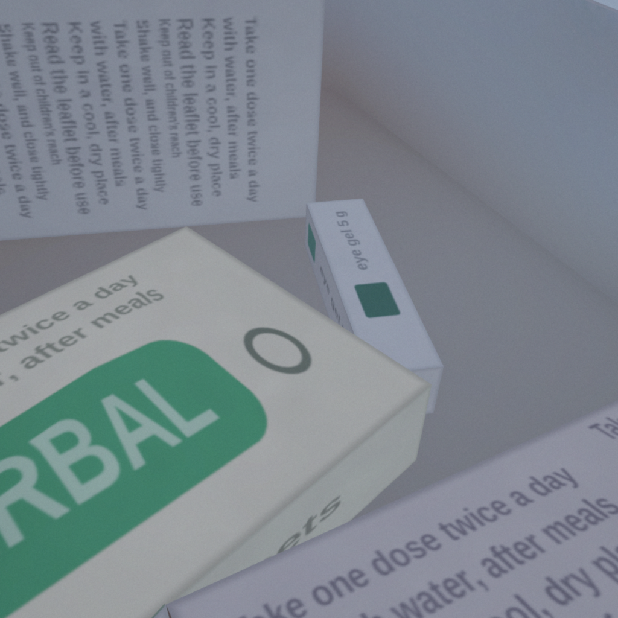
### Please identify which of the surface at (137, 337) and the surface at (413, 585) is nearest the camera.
the surface at (413, 585)

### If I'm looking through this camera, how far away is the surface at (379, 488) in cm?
17.5 cm

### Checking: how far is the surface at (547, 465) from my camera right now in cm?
13.2 cm

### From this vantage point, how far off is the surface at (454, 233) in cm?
26.7 cm

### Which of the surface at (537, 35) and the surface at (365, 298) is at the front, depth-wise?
the surface at (365, 298)

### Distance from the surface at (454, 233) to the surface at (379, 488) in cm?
12.2 cm

